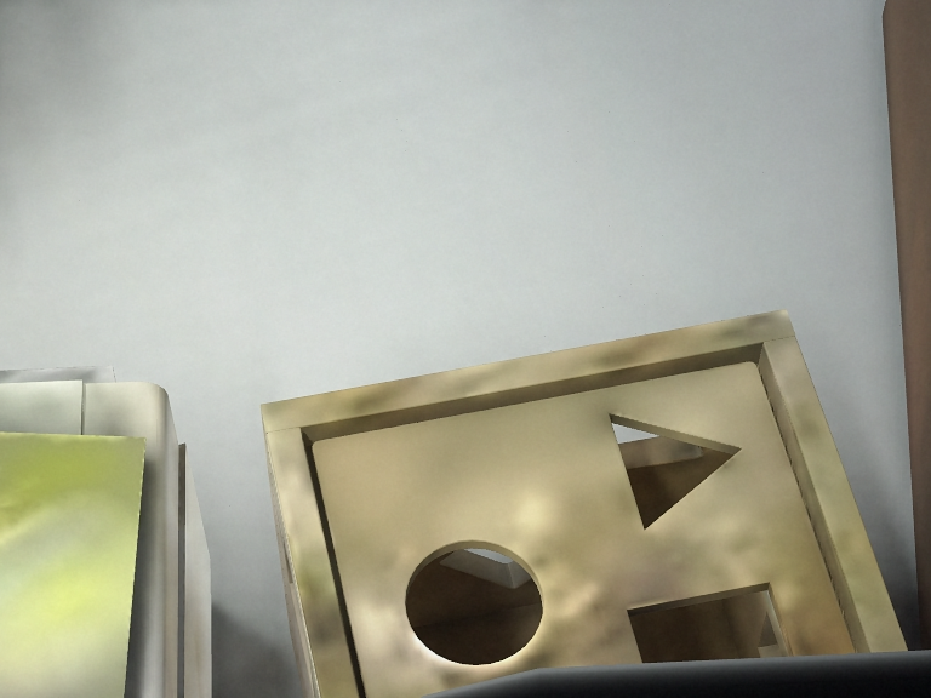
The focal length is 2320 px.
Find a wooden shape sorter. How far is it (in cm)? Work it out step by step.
Pixel: (384, 528)
Endpoints: (343, 591), (804, 506)
Span in pixels = √((804 - 343)² + (591 - 506)²) = 469 px
True span ≈ 11.8 cm
Depth = focal length × true span / span in pixels = 2320 × 11.8 / 469 = 58.4 cm
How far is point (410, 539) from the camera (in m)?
0.584
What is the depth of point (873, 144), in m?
0.812
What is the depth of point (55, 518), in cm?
57.0
